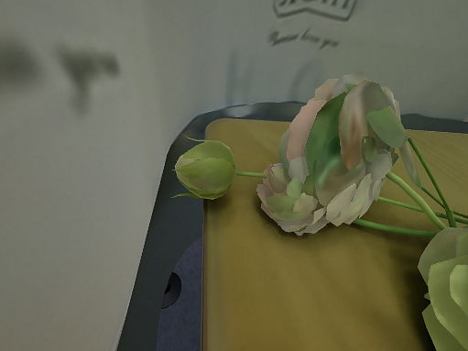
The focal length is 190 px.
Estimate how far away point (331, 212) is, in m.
0.08
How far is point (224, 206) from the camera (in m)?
0.11
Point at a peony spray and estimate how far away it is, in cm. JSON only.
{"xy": [309, 191], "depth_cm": 7.7}
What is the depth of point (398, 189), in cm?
14.1
